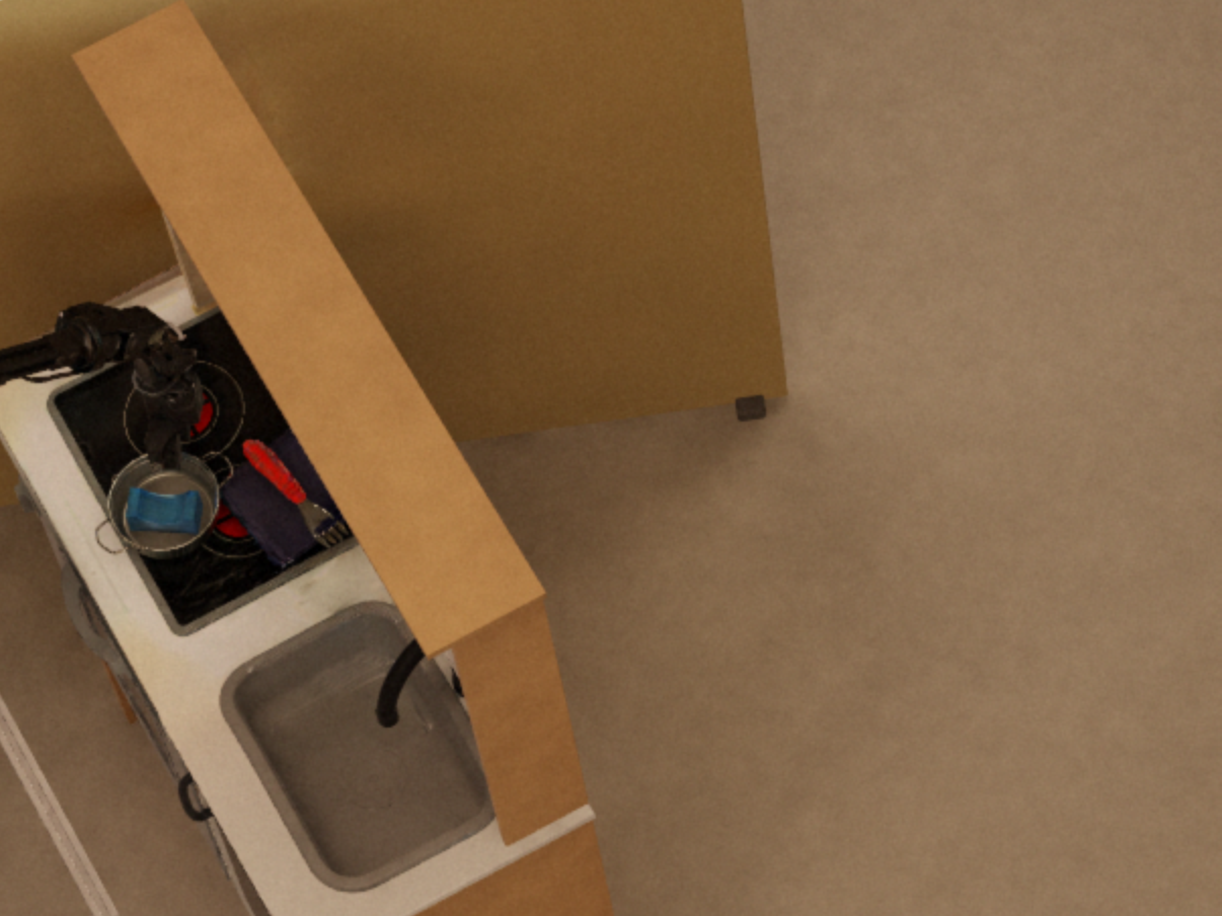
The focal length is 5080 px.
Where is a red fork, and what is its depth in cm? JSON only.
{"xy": [268, 467], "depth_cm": 447.8}
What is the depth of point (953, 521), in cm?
516.9
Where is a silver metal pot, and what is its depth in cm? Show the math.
Position in the image: (120, 489)
Edge pixels: (107, 505), (218, 505)
Size in the image = 218 - 107 = 111 px
Physical size: about 9.9 cm
Distance from the camera = focal length * physical size / size in the image = 5080 * 9.9 / 111 = 453.1 cm
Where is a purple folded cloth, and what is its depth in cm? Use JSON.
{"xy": [242, 489], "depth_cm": 448.4}
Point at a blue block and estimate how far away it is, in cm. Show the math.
Position in the image: (146, 517)
Edge pixels: (126, 510), (202, 512)
Size in the image = sqrt((202 - 126)^2 + (512 - 510)^2) = 76 px
Physical size: about 6.7 cm
Distance from the camera = focal length * physical size / size in the image = 5080 * 6.7 / 76 = 447.8 cm
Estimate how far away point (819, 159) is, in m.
5.383
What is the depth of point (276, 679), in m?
4.445
